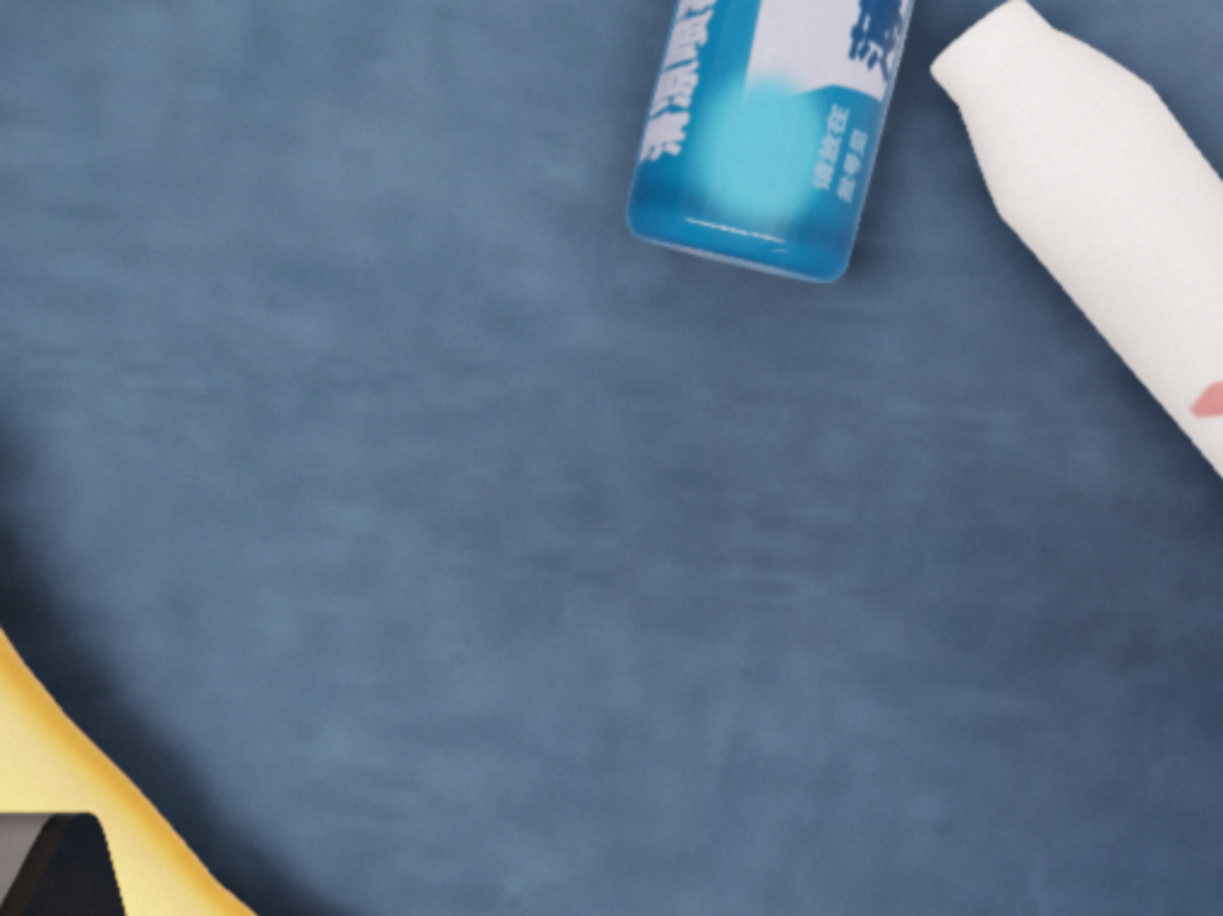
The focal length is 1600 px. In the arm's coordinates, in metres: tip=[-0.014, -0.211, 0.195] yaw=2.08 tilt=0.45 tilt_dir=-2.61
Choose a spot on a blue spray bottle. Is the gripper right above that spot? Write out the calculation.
Blue spray bottle: at (802, 113)
Where the gripper would land: (745, 499)
Offset right in the picture ≈ 0.010 m
Offset up in the picture ≈ 0.075 m
Picture right, in the arm's axes = (cos(yaw), sin(yaw)) = (cos(2.08), sin(2.08)) = (-0.487, 0.873)
Picture up, in the arm's axes = (-sin(yaw), cos(yaw)) = (-0.873, -0.487)
Move = offset right × picture right + offset up × picture up = 0.010 × (-0.487, 0.873) + 0.075 × (-0.873, -0.487) = (-0.070, -0.028) m
New position = tip + move = (-0.014, -0.211) + (-0.070, -0.028) = (-0.084, -0.239) m
Distance to move = √((-0.070)² + (-0.028)²) = 0.075 m
Lined up (within 0.02 m)? 0.075 ≥ 0.02, so no
